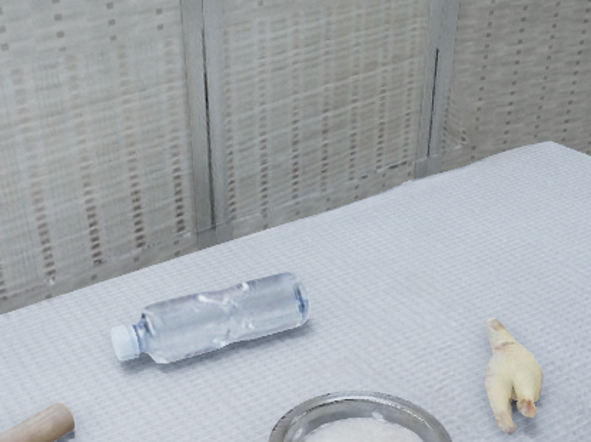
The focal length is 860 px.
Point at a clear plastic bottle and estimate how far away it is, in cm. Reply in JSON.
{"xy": [189, 313], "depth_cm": 76.5}
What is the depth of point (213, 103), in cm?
107.3
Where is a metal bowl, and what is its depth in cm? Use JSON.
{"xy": [338, 401], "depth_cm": 68.2}
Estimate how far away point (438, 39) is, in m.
1.326
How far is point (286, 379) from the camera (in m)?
0.767
